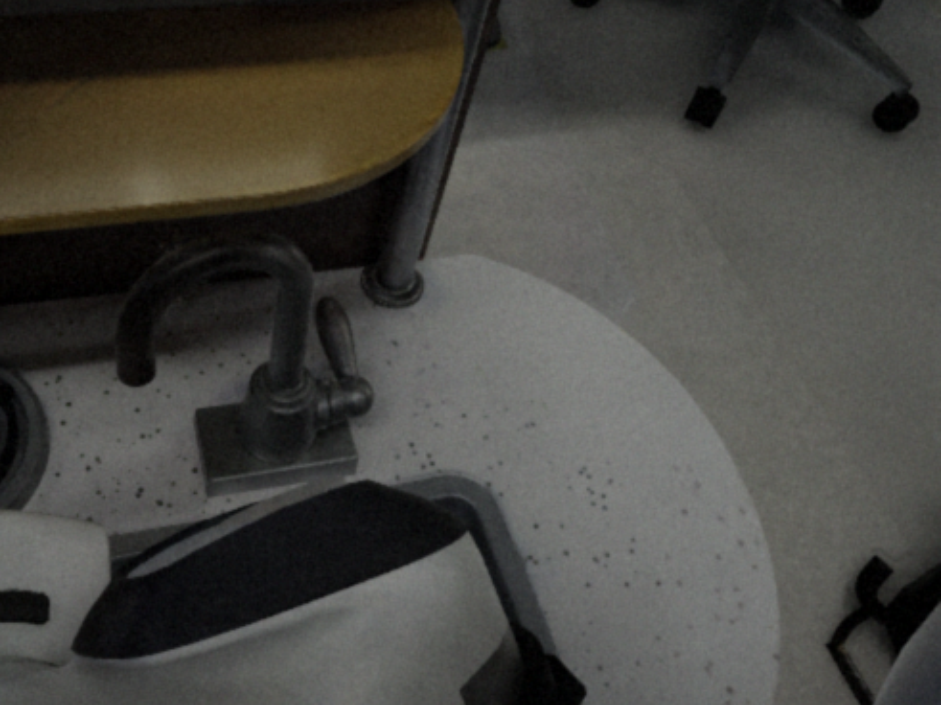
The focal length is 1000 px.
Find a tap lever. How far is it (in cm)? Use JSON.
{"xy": [344, 386], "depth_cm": 58.9}
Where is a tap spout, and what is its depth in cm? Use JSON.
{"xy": [263, 251], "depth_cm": 46.5}
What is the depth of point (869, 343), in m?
1.508
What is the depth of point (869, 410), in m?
1.421
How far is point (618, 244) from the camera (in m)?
1.584
